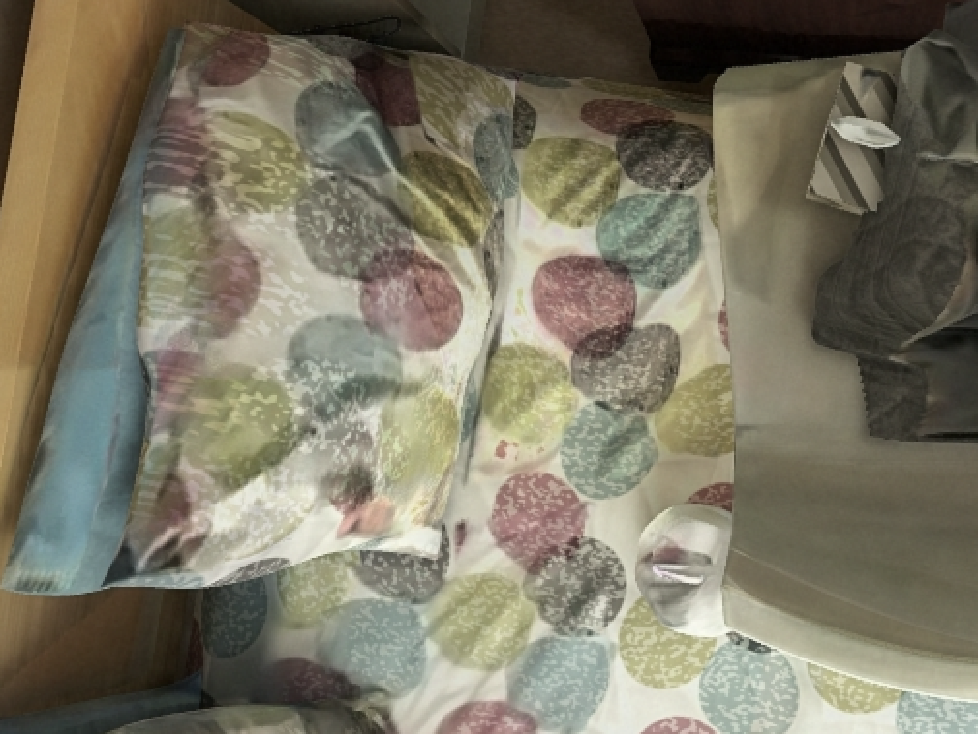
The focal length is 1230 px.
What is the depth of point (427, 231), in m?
1.48
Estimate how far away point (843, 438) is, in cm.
115.5
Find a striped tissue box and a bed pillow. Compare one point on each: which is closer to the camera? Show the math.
Striped tissue box: pixel (860, 140), depth: about 97.3 cm
Bed pillow: pixel (293, 146), depth: about 140.8 cm
Depths: 97.3 < 140.8
Closer to the camera: striped tissue box
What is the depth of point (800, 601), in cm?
84.3
